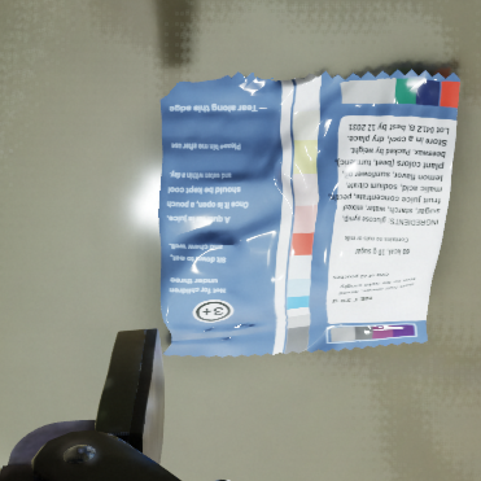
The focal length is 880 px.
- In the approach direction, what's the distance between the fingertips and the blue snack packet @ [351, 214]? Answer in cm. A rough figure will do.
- Approx. 4 cm
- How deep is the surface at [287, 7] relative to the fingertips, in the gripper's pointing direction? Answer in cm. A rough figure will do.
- Approx. 3 cm
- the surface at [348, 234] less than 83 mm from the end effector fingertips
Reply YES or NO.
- YES
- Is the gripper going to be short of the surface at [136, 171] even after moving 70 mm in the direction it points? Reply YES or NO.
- NO
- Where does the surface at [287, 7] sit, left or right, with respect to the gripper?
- Left
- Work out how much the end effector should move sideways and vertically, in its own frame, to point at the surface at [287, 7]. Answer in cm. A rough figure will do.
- 2 cm to the left / 6 cm up
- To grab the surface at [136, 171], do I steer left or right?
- Left
